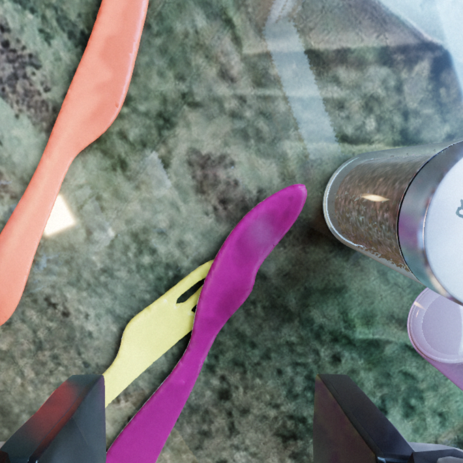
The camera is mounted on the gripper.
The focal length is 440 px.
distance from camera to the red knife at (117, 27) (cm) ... 17.4
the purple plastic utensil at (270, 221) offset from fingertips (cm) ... right: 2.8 / up: 4.7 / forward: 9.2
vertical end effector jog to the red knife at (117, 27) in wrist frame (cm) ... up: 12.3
